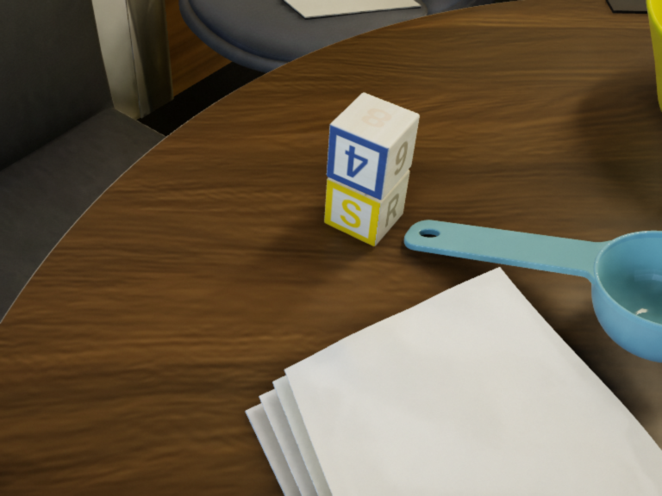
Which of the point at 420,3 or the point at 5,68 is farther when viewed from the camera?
the point at 420,3

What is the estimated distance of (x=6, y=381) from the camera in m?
0.311

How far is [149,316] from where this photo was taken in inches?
13.25

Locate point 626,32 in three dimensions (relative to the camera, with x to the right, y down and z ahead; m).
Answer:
(0.198, -0.144, 0.523)

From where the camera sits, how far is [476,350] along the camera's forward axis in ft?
1.019

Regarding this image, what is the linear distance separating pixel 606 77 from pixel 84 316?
34.1cm

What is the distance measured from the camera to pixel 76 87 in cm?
145.1

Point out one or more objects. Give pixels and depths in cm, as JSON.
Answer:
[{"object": "teal measuring cup", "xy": [628, 319], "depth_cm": 30.5}, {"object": "wooden number block", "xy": [357, 152], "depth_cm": 34.0}]

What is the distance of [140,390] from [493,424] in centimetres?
13.8

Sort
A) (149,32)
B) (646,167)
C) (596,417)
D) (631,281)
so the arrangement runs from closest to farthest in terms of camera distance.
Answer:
(596,417), (631,281), (646,167), (149,32)

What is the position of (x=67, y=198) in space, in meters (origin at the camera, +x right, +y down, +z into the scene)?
(-0.451, -0.085, 1.338)

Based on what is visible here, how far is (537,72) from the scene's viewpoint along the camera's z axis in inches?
19.04

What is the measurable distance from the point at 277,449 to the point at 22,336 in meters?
0.120

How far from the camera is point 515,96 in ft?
1.526

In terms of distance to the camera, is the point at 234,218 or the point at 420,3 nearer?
the point at 234,218

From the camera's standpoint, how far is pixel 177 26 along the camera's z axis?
209.3 centimetres

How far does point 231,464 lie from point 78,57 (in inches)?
50.60

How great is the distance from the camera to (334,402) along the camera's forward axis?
0.288 m
